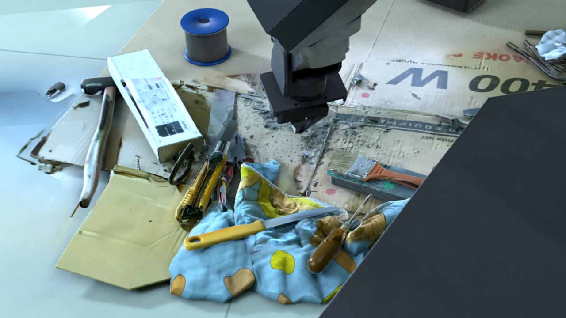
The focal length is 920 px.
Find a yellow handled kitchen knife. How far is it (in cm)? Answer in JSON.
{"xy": [255, 226], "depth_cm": 110.5}
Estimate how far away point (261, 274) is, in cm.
108.1
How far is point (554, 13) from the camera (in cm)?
152.3
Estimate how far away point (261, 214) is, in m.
1.125
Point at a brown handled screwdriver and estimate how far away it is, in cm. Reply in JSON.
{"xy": [321, 251], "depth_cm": 105.9}
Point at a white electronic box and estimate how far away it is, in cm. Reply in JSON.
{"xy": [155, 96], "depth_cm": 129.6}
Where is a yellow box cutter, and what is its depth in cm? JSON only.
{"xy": [200, 189], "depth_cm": 117.8}
